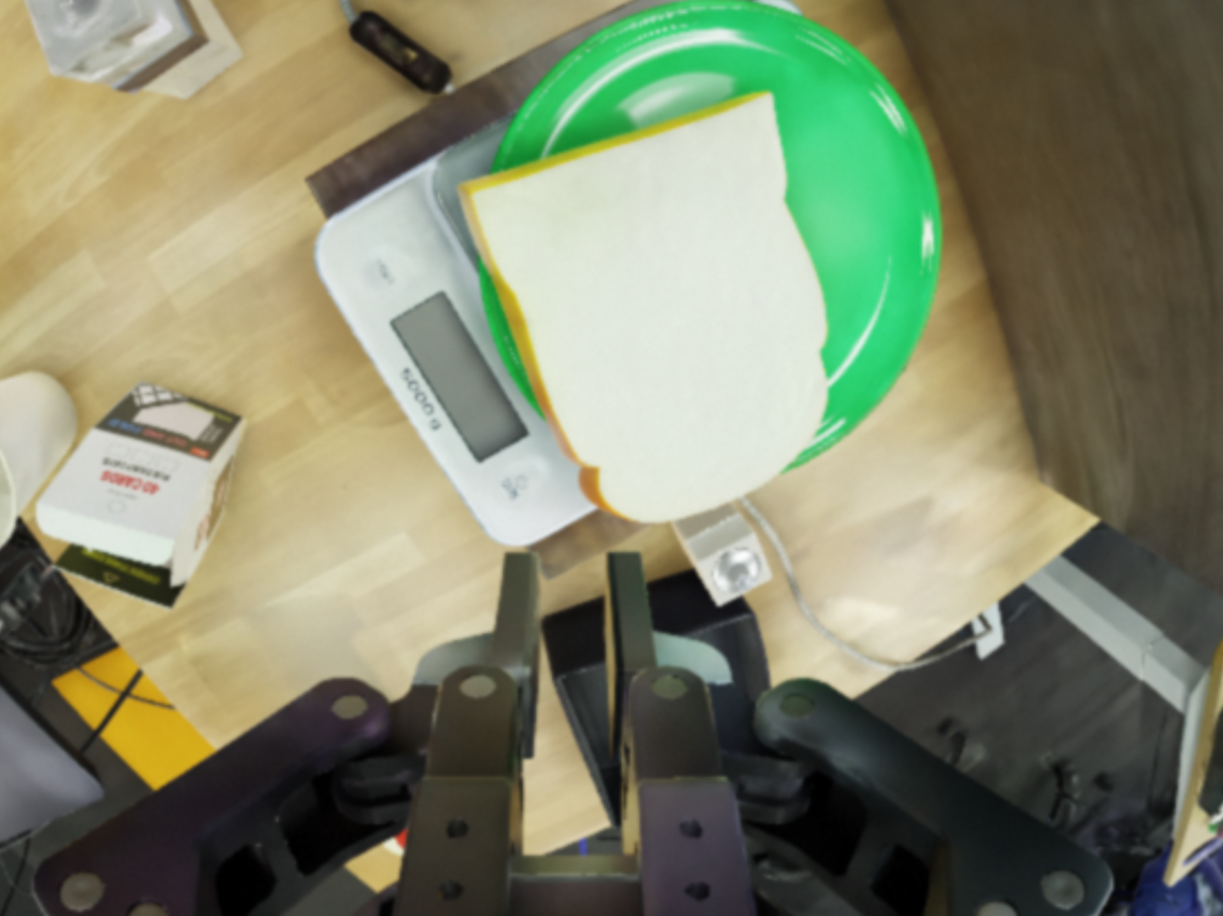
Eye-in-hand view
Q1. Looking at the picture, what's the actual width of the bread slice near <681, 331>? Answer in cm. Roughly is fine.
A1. 10cm

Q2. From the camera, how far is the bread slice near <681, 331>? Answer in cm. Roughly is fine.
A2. About 24cm from the camera.

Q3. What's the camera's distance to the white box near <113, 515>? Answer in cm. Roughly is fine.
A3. Around 29cm.

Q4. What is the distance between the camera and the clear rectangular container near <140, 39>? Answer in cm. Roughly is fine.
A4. I'd estimate 25cm.

